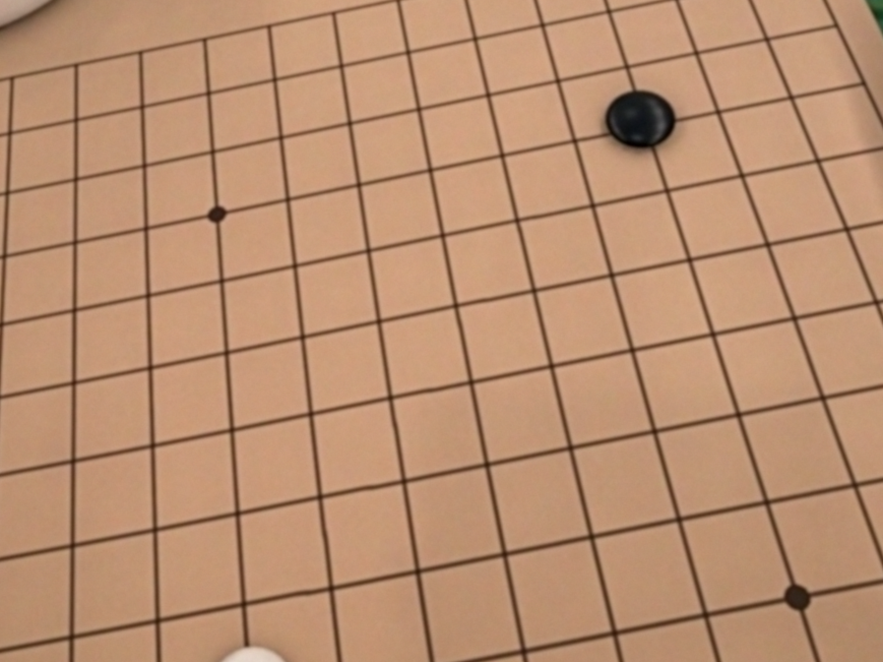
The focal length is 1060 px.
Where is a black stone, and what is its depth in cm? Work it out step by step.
Location: (658, 120)
Endpoints: (604, 119), (676, 119)
Size in pixels = 676 - 604 = 72 px
True size ≈ 2.2 cm
Distance = focal length × true size / size in pixels = 1060 × 2.2 / 72 = 32.4 cm
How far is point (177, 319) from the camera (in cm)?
31.2
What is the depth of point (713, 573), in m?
0.262
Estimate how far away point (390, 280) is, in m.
0.311
